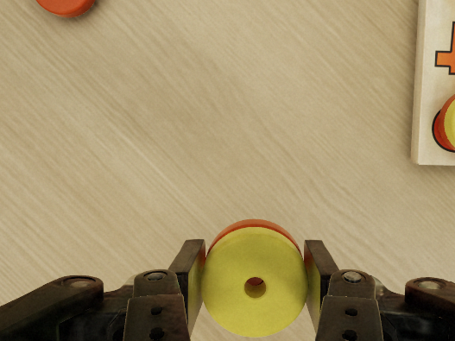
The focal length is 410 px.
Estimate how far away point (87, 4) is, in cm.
24.3
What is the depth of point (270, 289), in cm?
13.8
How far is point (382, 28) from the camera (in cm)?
24.6
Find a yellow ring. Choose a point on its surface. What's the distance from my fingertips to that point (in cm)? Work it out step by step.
Where the fingertips would meet: at (254, 263), depth: about 15.7 cm
Yellow ring: at (222, 262), depth: about 13.7 cm
Forward = object depth - fingertip depth = 13.7 - 15.7 = -2.0 cm
Right of the fingertips: about -1.1 cm
Down from the fingertips: about -0.6 cm
Total distance = sqrt(forward^2 + right^2 + down^2) = sqrt((-2.0)^2 + (-1.1)^2 + (-0.6)^2) = 2.4 cm
